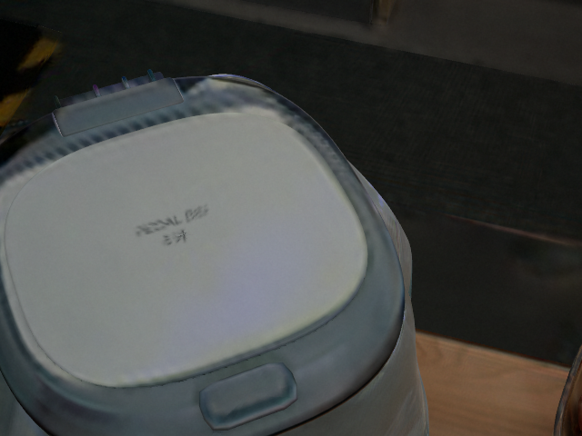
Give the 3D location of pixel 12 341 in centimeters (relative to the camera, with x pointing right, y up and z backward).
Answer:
(-12.2, -5.4, -47.5)

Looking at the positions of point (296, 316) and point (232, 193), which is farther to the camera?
point (232, 193)

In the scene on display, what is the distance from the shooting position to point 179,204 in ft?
1.70

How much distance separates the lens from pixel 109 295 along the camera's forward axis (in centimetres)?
48.6

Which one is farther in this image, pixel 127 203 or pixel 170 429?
pixel 127 203

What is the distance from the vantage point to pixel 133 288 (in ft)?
1.60

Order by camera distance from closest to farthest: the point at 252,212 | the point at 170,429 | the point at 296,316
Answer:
the point at 170,429 → the point at 296,316 → the point at 252,212

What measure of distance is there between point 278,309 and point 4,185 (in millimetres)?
154

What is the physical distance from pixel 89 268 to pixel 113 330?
0.04m

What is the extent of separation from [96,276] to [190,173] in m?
0.07

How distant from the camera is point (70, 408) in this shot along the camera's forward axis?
45.5 centimetres

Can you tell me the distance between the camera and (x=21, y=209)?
519 millimetres

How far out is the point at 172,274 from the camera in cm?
49.3

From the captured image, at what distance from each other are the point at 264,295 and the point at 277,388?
0.151ft

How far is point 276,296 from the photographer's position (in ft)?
1.59

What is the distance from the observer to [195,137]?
1.799 feet

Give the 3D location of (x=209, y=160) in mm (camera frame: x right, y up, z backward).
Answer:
(-40, 29, -538)
